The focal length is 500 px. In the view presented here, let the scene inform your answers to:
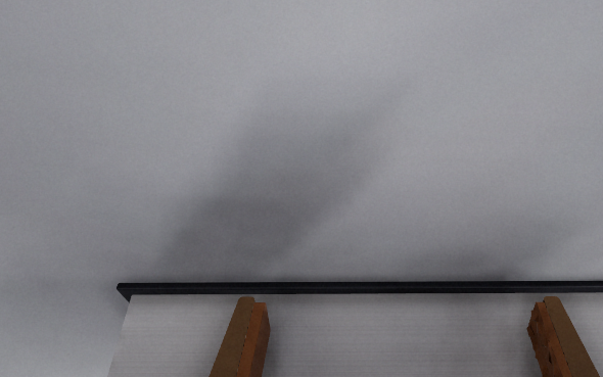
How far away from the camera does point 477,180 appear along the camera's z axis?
0.363 feet

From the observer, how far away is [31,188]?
12.6 centimetres

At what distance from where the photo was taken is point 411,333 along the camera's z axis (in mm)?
147

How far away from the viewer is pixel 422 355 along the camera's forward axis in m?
0.14

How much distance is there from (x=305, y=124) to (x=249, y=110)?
0.01 meters

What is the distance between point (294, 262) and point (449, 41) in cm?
8.5

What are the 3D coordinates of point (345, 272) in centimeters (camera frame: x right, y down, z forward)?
(1.4, 2.6, 15.1)

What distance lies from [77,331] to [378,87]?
16.6cm

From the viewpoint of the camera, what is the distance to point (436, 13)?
7.7cm

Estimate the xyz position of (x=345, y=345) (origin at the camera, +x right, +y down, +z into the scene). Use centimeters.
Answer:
(1.4, 4.7, 14.7)

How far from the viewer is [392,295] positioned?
6.10 inches

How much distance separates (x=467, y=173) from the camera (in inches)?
4.28

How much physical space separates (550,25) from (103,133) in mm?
88

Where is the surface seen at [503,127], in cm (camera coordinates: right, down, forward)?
(4.1, -1.2, 9.6)

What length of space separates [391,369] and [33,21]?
118 mm

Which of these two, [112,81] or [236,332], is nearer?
[112,81]

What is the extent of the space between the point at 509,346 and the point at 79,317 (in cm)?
14.9

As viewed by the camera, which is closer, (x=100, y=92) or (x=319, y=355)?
(x=100, y=92)

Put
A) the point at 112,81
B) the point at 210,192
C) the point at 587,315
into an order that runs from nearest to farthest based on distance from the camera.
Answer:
the point at 112,81
the point at 210,192
the point at 587,315

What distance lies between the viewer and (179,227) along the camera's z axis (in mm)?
136

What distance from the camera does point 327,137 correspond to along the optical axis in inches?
4.06

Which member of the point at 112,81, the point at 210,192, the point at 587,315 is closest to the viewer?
the point at 112,81
